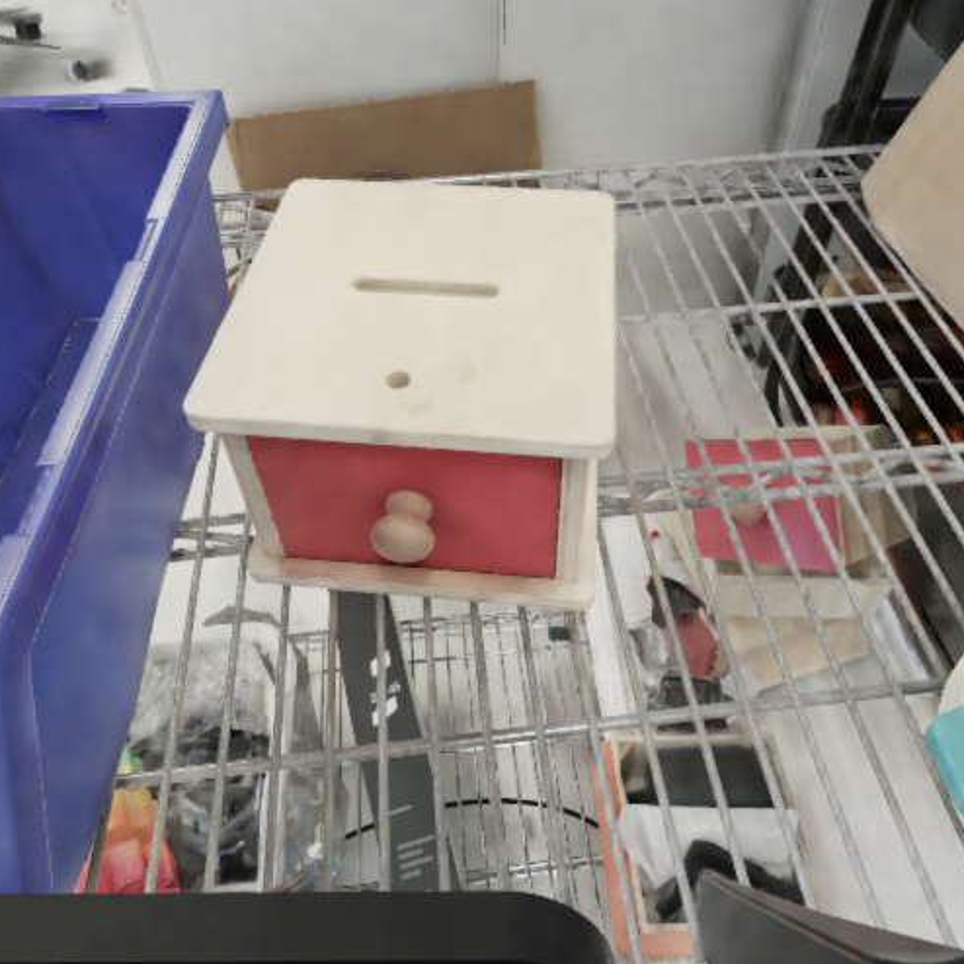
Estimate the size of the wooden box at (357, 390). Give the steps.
Real size ~ 14.9 cm
Edge pixels: (193, 383), (614, 402)
Size in the image = sqrt((614 - 193)**2 + (402 - 383)**2) = 421 px
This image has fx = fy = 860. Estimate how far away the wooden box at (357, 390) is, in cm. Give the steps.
Distance = focal length * real size / size in the image = 860 * 14.9 / 421 = 30.4 cm
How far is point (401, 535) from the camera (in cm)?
31.1
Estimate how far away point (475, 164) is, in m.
1.25
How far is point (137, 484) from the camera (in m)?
0.33
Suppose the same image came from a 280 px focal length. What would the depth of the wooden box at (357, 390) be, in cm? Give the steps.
Distance = focal length * real size / size in the image = 280 * 14.9 / 421 = 9.9 cm
